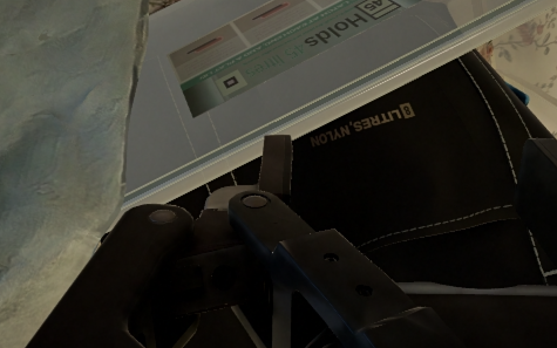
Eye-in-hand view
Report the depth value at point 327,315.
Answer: about 87 mm
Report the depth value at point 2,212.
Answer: about 248 mm
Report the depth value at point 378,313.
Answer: about 84 mm
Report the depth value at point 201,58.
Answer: about 382 mm
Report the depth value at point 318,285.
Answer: about 89 mm
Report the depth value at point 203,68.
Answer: about 371 mm
